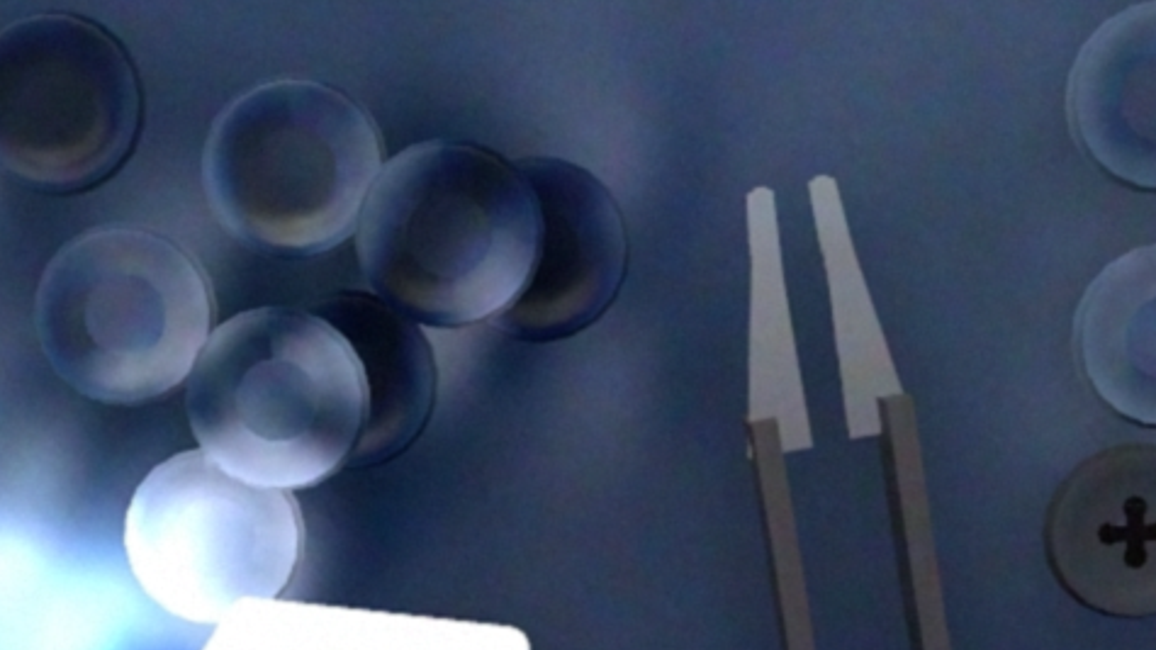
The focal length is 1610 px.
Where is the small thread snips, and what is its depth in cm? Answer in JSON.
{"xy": [779, 376], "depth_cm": 16.9}
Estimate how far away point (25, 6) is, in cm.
17.2
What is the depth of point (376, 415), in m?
0.17
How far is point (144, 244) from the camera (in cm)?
17.2
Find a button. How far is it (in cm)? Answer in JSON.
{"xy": [91, 118], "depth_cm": 17.1}
